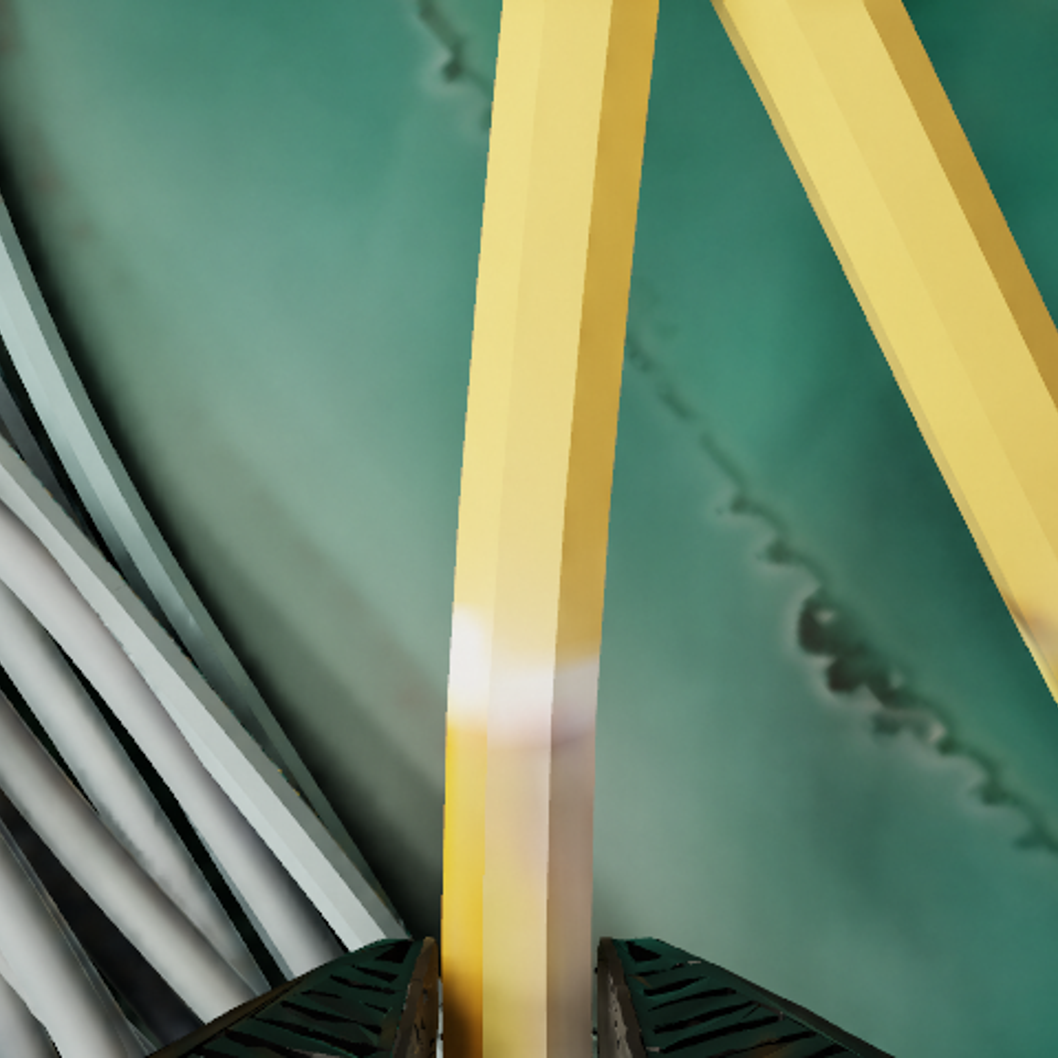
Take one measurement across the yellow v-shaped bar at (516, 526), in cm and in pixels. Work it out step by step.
Actual span ≈ 1.3 cm
Edges: (458, 523), (608, 532)
Span in pixels = sqrt((608 - 458)^2 + (532 - 523)^2) = 150 px
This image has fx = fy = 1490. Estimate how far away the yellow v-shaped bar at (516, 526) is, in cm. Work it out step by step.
Distance from the camera = focal length * actual span / span in pixels = 1490 * 1.3 / 150 = 12.9 cm
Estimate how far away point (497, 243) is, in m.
0.12
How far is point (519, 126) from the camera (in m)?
0.12
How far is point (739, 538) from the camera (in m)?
0.18
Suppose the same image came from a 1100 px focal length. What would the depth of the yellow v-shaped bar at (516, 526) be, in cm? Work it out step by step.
Distance from the camera = focal length * actual span / span in pixels = 1100 * 1.3 / 150 = 9.5 cm
